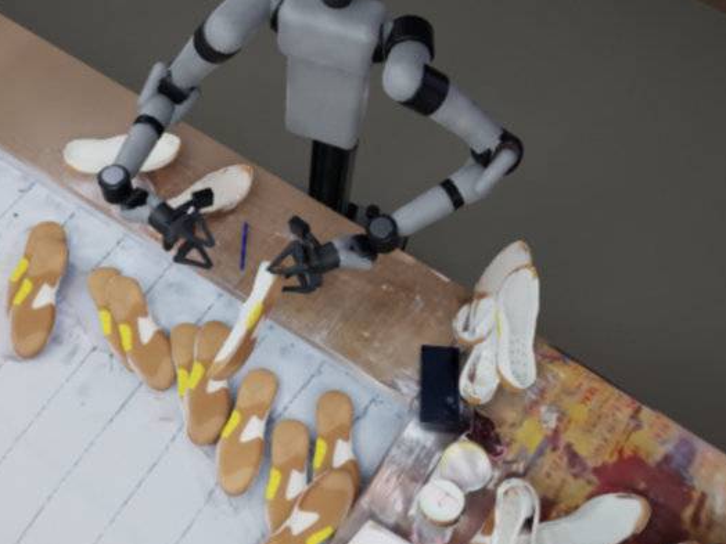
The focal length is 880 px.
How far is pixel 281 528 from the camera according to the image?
1685 mm

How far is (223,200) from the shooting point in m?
1.999

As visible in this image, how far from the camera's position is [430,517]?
1.539m

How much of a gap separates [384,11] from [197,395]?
848mm

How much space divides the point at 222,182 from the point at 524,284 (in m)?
0.724

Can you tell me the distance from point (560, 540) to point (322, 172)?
1111 millimetres

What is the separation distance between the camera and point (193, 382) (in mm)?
1787

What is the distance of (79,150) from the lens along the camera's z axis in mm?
2010

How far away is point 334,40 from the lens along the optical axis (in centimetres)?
165.2

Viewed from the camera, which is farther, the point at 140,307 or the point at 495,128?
the point at 140,307

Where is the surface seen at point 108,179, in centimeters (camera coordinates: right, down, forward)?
(-50.7, -18.5, 172.5)

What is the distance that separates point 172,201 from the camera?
1.967 metres

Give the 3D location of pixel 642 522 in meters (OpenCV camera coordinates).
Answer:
(0.537, 0.482, 1.719)

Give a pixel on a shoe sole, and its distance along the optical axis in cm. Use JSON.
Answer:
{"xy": [254, 319], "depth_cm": 164.8}

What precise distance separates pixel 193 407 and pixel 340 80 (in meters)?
0.731

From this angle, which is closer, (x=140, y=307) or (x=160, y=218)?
(x=160, y=218)

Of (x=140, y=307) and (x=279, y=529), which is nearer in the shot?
(x=279, y=529)

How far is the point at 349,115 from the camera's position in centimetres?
187.8
